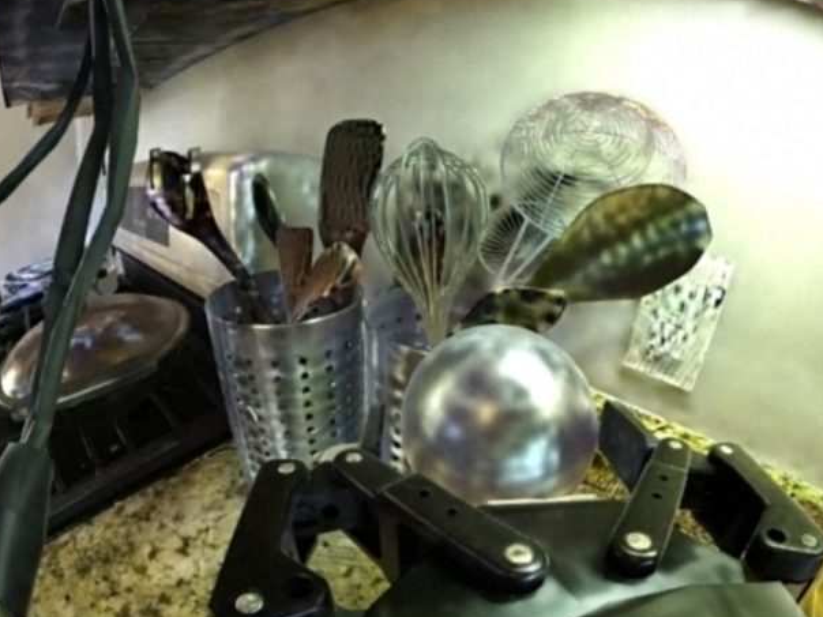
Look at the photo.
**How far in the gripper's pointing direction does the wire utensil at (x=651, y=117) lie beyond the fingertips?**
approximately 11.1 cm

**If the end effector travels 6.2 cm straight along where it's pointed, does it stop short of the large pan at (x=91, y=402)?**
yep

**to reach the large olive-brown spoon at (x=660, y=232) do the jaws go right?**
yep

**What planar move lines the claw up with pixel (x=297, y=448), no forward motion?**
left: 12.4 cm / down: 8.1 cm

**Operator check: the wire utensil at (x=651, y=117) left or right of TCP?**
right

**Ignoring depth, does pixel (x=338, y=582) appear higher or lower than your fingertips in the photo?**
lower

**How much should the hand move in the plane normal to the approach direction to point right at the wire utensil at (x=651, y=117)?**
right: 13.2 cm / up: 16.8 cm

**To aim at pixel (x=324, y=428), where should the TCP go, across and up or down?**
left: 10.2 cm / down: 6.7 cm

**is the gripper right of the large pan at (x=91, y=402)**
yep

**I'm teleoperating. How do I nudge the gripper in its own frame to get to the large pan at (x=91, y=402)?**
left: 34.2 cm / down: 5.5 cm / forward: 12.1 cm

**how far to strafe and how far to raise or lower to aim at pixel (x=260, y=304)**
left: 16.3 cm / up: 1.8 cm

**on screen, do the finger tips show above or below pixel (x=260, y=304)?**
below

